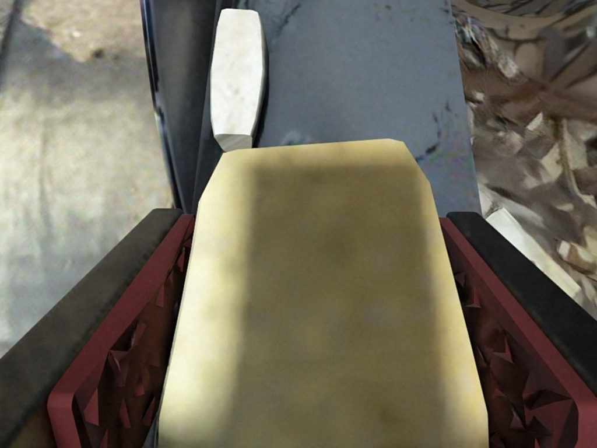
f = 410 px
Is it more than 0.9 meters from the camera to point (509,13)? (Y/N) Y
Is it more than 0.1 meters from the camera to the small pale offcut @ (235,44)? (Y/N) Y
Is it more than 0.1 meters from the camera to point (503,333)? (Y/N) N
Is it more than 0.05 meters from the camera to point (143,14)? (Y/N) Y
